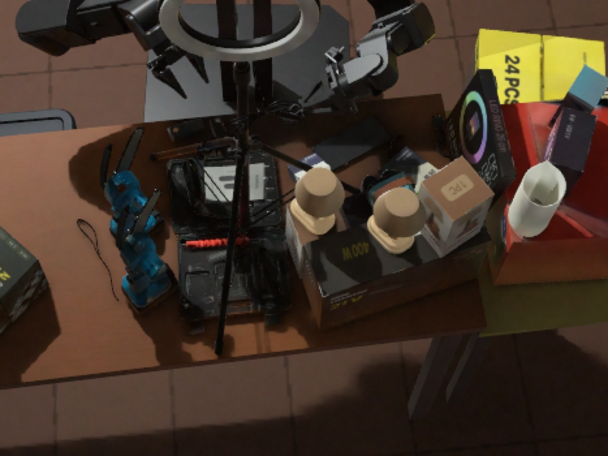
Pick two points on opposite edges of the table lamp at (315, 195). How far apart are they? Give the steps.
Physical size ≈ 9.9 cm
Opposite edges: (299, 179), (334, 214)
Apparent size = √((334 − 299)² + (214 − 179)²) = 49 px
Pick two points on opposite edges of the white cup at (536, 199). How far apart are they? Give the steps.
Physical size ≈ 8.0 cm
Opposite edges: (518, 190), (555, 208)
Apparent size = √((555 − 518)² + (208 − 190)²) = 41 px
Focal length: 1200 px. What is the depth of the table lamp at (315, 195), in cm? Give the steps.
Depth = focal length × physical size / apparent size = 1200 × 9.9 / 49 = 242.4 cm
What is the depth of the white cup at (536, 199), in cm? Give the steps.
Depth = focal length × physical size / apparent size = 1200 × 8.0 / 41 = 234.1 cm
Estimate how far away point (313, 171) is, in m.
2.353
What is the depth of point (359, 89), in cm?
239.5
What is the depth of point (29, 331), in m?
2.583
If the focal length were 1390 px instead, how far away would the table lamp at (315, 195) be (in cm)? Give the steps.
Depth = focal length × physical size / apparent size = 1390 × 9.9 / 49 = 280.8 cm
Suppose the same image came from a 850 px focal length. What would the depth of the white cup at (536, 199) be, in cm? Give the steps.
Depth = focal length × physical size / apparent size = 850 × 8.0 / 41 = 165.9 cm
